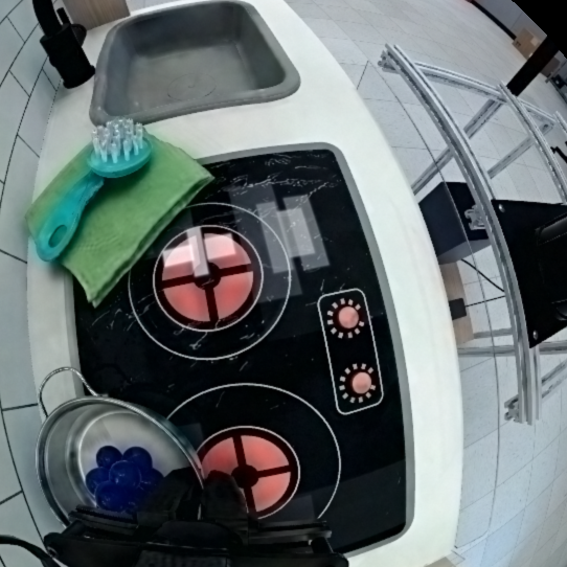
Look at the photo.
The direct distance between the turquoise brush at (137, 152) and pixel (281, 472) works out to 20.2 cm.
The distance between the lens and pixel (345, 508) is 13.1 cm.
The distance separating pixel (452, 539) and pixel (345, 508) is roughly 12.1 cm.
